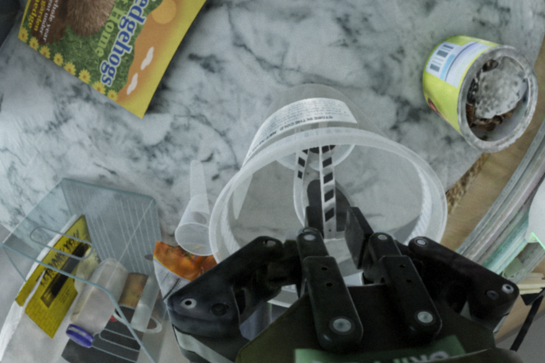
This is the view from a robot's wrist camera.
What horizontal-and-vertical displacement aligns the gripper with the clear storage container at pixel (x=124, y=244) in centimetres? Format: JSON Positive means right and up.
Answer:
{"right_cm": -17.5, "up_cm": -5.1}
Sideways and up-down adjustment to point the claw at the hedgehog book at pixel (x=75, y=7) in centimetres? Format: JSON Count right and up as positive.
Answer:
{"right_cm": -21.2, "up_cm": 16.9}
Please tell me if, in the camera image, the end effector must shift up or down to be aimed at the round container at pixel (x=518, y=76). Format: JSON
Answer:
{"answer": "up"}
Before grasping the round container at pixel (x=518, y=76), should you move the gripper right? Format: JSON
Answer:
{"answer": true}
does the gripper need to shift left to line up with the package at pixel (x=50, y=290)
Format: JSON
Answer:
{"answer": true}
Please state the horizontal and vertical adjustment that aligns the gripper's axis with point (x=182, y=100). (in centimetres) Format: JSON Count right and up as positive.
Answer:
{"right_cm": -11.9, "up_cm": 7.2}
